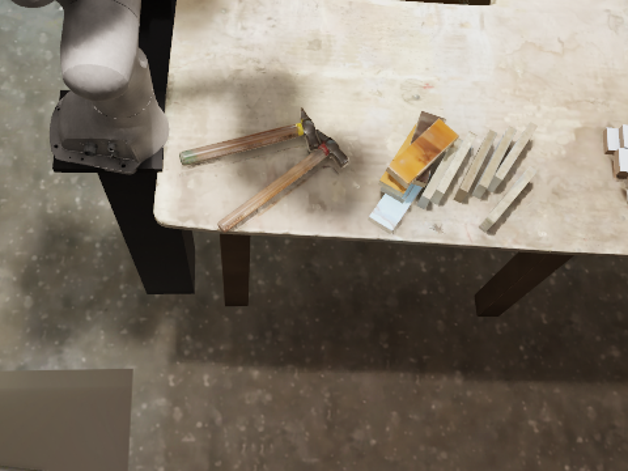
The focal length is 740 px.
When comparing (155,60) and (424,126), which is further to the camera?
(155,60)

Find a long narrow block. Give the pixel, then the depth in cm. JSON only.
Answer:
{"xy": [437, 178], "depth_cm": 139.3}

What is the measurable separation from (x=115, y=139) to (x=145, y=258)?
0.63 metres

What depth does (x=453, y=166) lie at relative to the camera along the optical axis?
140.0cm

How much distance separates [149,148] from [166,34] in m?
0.45

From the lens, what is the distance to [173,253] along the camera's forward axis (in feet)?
6.11

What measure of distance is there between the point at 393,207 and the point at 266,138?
10.88 inches

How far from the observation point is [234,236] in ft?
5.44

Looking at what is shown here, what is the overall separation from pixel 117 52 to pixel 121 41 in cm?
2.0

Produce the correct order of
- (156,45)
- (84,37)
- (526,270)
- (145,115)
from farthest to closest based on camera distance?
(526,270), (156,45), (145,115), (84,37)

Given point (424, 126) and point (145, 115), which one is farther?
point (424, 126)

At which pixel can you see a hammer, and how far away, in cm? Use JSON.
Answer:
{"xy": [291, 132], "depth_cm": 142.8}

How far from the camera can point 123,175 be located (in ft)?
4.73

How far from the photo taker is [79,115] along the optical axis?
51.74 inches

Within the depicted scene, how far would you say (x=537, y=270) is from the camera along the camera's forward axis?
1.84 metres

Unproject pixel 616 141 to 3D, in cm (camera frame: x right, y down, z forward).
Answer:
(60.5, -18.7, 149.4)

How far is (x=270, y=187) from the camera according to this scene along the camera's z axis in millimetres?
1382

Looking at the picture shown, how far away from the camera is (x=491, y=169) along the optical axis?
1.41 metres

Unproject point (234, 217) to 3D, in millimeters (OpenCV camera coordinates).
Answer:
(-145, -33, 1355)
